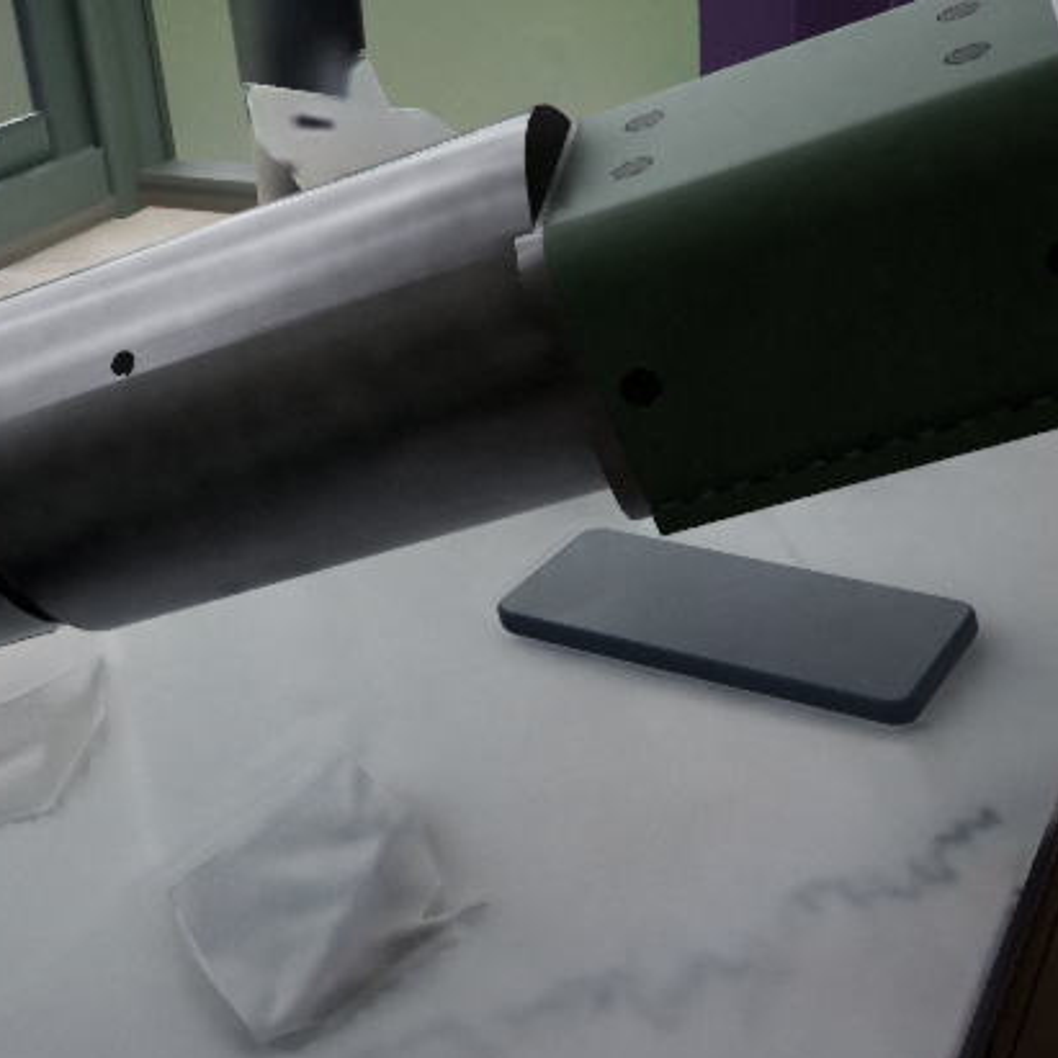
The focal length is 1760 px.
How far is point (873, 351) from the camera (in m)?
0.269
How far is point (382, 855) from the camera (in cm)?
54.3
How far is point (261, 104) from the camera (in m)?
0.785
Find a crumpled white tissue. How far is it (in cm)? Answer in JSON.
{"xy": [292, 920], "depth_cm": 50.6}
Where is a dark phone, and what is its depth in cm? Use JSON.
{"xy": [773, 649], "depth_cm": 64.2}
